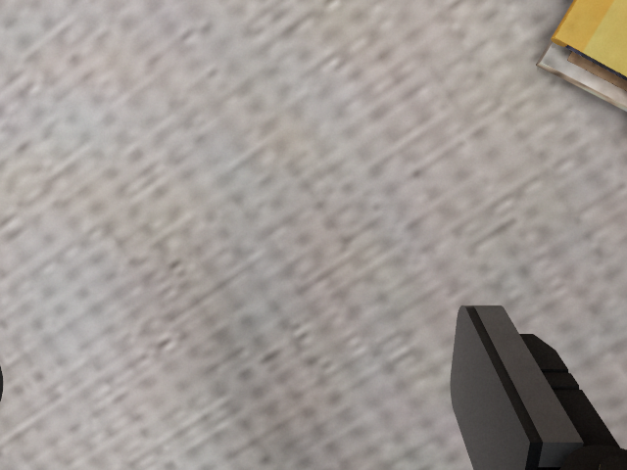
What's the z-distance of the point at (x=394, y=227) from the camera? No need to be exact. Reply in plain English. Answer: That's 22 cm.
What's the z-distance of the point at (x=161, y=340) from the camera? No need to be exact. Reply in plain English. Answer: That's 23 cm.
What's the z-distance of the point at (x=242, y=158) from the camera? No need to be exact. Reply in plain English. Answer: That's 22 cm.
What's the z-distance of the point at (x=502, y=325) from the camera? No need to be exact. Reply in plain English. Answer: That's 10 cm.
